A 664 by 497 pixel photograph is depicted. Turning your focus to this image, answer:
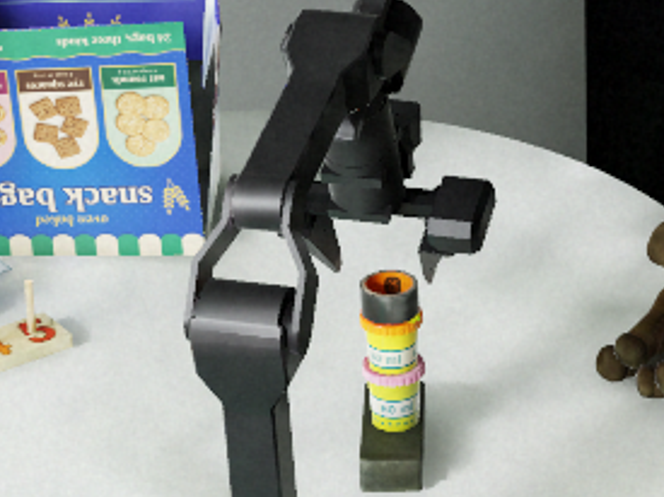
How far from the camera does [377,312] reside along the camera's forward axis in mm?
2642

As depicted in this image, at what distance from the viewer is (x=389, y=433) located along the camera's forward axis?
2.69 meters

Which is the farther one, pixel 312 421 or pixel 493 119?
pixel 493 119

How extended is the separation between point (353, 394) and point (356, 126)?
16.32 inches

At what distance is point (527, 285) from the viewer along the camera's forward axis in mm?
2961

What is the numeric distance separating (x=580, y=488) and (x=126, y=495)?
36.4 cm

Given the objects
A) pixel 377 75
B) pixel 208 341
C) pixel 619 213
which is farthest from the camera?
pixel 619 213

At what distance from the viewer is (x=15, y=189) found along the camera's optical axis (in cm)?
301.5

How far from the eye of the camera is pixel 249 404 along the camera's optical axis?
231.9 centimetres

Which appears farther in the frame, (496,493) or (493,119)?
(493,119)

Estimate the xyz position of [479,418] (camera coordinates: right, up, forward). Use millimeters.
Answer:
(122, -141, 2766)

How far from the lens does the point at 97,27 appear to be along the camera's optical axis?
9.648 feet

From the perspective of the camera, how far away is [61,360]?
2.88 m

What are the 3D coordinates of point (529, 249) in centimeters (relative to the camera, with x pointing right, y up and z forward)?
(17.9, -0.1, 302.0)

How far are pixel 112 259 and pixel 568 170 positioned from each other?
44.7 cm

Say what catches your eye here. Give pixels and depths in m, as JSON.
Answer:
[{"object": "tape roll", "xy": [402, 302], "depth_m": 2.638}, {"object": "yellow container", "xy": [387, 353], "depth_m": 2.660}, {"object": "dark grey block", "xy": [380, 466], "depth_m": 2.661}]

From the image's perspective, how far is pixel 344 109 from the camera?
7.902 ft

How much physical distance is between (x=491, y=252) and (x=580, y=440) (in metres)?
0.33
